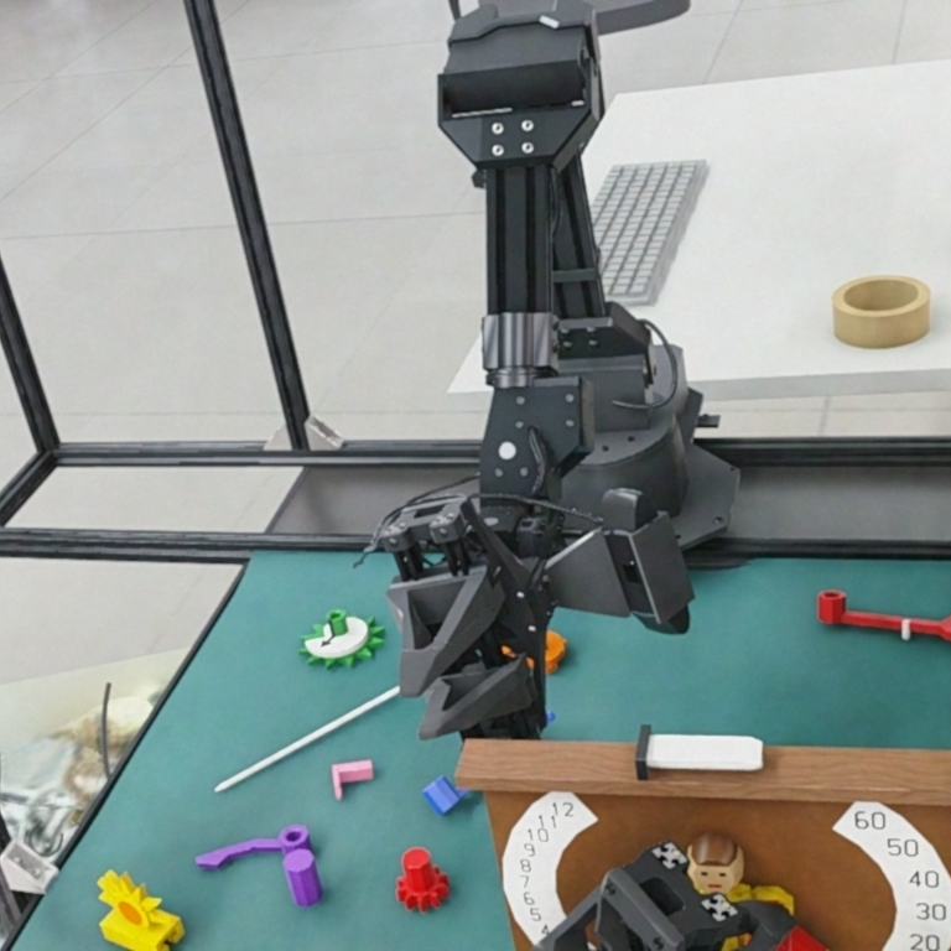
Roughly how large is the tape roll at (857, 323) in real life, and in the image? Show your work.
Real size ≈ 9.2 cm
Opposite edges: (832, 312), (931, 312)
Size in the image = 931 − 832 = 99 px
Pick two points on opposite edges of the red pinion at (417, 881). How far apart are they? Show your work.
Real size ≈ 3.6 cm
Opposite edges: (402, 863), (438, 906)
Size in the image = √((438 − 402)² + (906 − 863)²) = 56 px
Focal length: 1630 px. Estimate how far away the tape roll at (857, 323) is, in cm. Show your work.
Depth = focal length × real size ÷ size in the image = 1630 × 9.2 ÷ 99 = 151.5 cm
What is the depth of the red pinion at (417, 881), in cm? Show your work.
Depth = focal length × real size ÷ size in the image = 1630 × 3.6 ÷ 56 = 104.8 cm
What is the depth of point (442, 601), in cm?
90.4
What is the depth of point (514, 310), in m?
1.043
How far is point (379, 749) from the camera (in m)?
1.194
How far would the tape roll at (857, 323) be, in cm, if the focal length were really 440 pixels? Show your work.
Depth = focal length × real size ÷ size in the image = 440 × 9.2 ÷ 99 = 40.9 cm
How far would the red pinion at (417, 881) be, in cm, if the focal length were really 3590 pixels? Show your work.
Depth = focal length × real size ÷ size in the image = 3590 × 3.6 ÷ 56 = 230.8 cm
